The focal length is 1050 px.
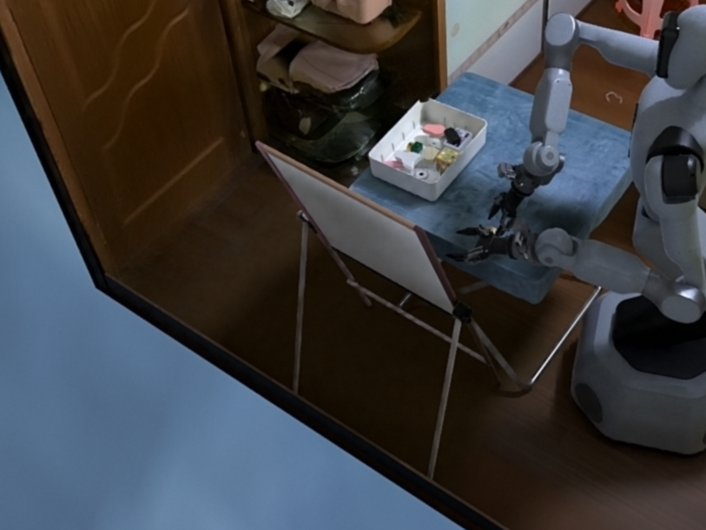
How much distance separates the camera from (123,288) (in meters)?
3.91

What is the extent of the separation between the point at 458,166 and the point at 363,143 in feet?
3.72

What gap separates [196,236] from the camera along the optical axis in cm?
414.6

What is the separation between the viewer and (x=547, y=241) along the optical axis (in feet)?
8.96

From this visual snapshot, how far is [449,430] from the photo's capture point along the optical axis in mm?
3493

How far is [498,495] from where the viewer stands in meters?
3.33

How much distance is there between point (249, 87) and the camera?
4.16 metres

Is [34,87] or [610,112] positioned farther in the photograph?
[610,112]

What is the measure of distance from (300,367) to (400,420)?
1.378 feet

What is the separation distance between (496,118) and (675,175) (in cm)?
102.2

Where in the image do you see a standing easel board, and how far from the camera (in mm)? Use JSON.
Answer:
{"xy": [365, 241], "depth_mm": 2950}

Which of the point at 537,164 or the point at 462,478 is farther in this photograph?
the point at 462,478

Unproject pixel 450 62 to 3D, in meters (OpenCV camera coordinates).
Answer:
(0.370, -0.770, 3.988)

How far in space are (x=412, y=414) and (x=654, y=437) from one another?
77.6cm

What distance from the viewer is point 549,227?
10.170 ft

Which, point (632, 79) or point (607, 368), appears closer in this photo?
point (607, 368)

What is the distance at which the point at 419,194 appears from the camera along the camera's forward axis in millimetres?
3210

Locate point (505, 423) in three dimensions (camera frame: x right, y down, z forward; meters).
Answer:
(0.504, 0.522, 3.491)
